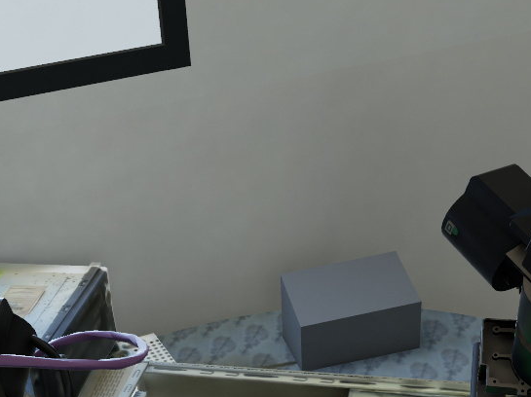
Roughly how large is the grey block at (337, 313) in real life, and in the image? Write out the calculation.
True size ≈ 17.1 cm
Endpoints: (282, 325), (418, 297)
Apparent size = √((418 − 282)² + (325 − 297)²) = 139 px
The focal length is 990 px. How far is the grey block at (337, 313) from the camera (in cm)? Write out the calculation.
Depth = focal length × true size / apparent size = 990 × 17.1 / 139 = 121.8 cm
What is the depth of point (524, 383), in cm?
73.4
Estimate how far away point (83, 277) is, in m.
1.145
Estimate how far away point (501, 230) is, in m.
0.684
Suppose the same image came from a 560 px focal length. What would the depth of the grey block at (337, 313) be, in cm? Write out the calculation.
Depth = focal length × true size / apparent size = 560 × 17.1 / 139 = 68.9 cm
